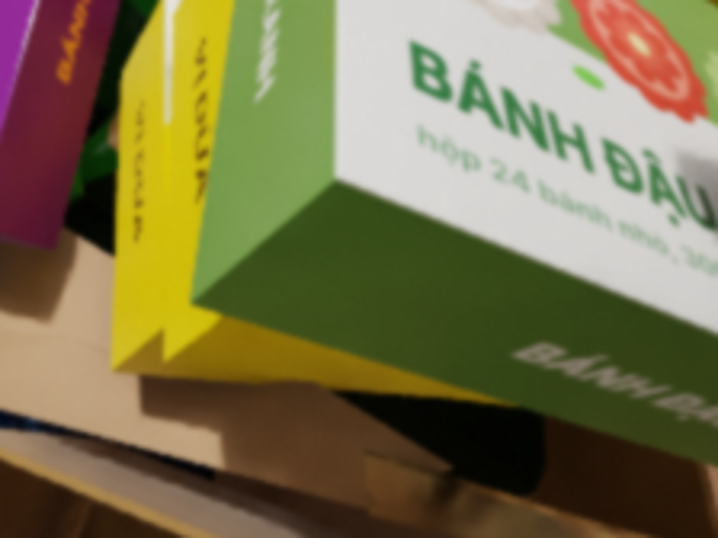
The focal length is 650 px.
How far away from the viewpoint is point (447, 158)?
0.348 feet

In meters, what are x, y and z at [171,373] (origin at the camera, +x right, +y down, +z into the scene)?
(-0.066, 0.036, 0.221)

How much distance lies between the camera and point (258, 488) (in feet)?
2.229

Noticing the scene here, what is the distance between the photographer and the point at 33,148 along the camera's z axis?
0.210 meters

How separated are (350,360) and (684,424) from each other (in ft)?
0.255

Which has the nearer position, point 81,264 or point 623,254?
point 623,254

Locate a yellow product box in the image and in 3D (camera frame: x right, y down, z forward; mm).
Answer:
(145,248), at (-70, -7, 201)

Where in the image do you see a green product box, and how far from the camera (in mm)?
(655,228), 136 mm

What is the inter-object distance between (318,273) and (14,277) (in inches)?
7.45

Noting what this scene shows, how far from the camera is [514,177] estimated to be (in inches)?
4.53

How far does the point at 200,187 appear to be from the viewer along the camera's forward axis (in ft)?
0.561

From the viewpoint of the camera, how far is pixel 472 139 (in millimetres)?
113

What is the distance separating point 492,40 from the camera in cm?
13.2

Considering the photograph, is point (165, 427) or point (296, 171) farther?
point (165, 427)

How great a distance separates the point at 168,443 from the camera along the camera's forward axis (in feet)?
0.794

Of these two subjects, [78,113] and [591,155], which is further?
[78,113]

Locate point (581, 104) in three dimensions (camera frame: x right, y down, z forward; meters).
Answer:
(0.044, -0.035, 0.142)

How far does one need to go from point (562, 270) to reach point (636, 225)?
2.8 cm

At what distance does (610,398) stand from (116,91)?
0.243 meters
